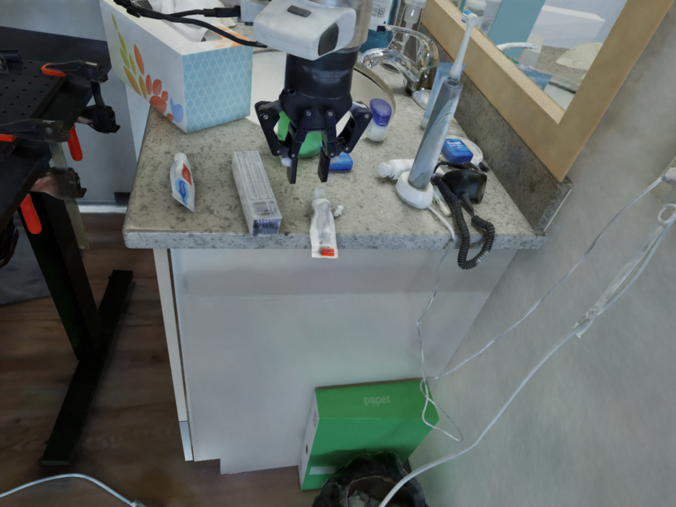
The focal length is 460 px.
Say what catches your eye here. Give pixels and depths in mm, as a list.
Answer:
- long toothpaste box [251,187]: 573 mm
- squeezed toothpaste tube [178,174]: 581 mm
- electric toothbrush [437,116]: 575 mm

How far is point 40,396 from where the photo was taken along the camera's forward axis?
3.976 ft

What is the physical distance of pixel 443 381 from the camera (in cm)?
97.5

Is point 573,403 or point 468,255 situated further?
point 468,255

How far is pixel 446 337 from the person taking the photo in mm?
875

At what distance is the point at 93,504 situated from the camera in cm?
105.8

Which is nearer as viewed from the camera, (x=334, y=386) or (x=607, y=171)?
(x=607, y=171)

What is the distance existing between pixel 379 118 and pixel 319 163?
7.88 inches

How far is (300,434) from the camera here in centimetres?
106.7

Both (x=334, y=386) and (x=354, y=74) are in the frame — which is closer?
(x=334, y=386)

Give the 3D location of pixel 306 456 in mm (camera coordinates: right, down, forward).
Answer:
(-74, 468, 1048)

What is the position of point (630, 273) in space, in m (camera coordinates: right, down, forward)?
(0.340, 0.023, 0.528)

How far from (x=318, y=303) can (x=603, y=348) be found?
1.308 ft

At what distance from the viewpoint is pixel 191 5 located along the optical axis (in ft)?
2.23

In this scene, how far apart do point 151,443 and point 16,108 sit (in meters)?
0.85

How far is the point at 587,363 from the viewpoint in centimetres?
59.1

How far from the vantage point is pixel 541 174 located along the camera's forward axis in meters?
0.65

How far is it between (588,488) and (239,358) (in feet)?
1.81
